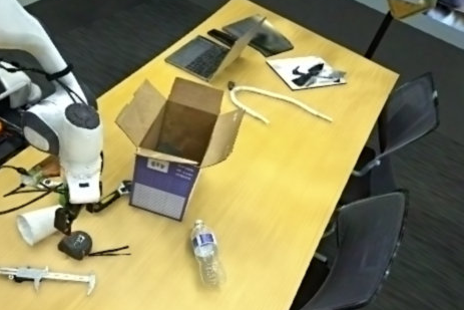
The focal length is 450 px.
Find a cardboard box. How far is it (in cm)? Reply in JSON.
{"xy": [189, 106], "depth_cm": 132.0}
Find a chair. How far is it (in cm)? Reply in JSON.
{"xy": [361, 227], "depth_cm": 135.0}
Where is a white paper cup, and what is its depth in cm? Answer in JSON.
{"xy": [27, 225], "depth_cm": 118.7}
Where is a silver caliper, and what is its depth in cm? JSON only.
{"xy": [29, 276], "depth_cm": 108.7}
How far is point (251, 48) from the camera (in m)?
2.153
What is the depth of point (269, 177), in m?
1.541
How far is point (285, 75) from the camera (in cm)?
202.3
